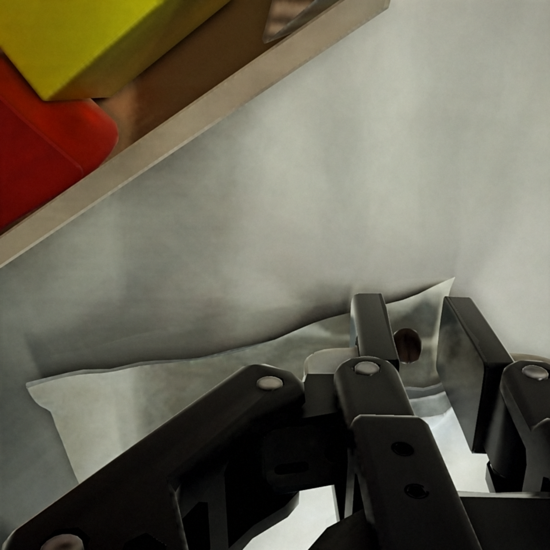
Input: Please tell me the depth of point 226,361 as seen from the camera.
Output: About 179 mm.
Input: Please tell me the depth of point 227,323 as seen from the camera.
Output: About 188 mm.
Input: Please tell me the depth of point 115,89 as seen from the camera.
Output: About 156 mm.
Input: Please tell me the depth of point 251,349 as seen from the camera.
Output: About 177 mm.
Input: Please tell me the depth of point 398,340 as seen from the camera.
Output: About 170 mm.
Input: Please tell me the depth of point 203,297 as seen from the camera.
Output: About 186 mm.
